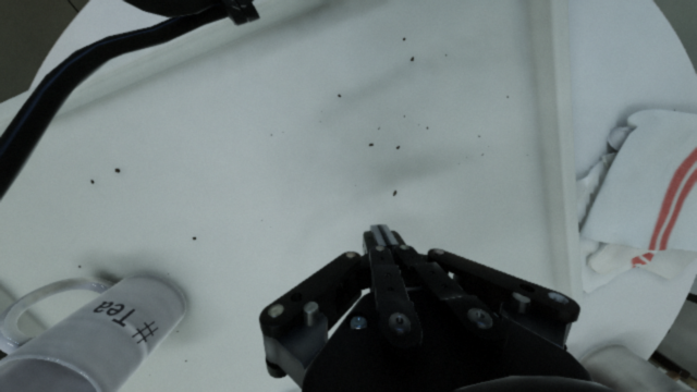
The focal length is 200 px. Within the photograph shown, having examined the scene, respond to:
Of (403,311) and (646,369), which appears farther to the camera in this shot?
(646,369)

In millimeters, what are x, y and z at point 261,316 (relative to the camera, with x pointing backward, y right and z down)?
(-76, -32, 45)

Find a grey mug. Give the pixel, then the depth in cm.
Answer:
[145,313], 20.6 cm

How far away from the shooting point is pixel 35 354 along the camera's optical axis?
15.0 centimetres

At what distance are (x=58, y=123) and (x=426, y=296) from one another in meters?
0.343

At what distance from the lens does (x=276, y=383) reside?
0.981 ft

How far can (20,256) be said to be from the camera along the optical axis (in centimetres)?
22.7

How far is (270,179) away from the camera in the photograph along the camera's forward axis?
21.7 centimetres

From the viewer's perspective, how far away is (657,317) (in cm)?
30.7

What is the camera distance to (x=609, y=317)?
0.302m

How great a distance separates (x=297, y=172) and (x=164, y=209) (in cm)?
15.0

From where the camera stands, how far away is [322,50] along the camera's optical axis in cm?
18.7

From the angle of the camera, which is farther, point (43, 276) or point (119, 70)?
point (43, 276)

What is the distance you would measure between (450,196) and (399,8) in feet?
0.620

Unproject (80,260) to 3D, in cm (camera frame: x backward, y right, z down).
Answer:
(-23.2, -30.6, 7.4)

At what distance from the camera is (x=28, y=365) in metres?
0.175

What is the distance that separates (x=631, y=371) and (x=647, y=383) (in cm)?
1.5

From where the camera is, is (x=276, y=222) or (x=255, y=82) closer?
(x=255, y=82)
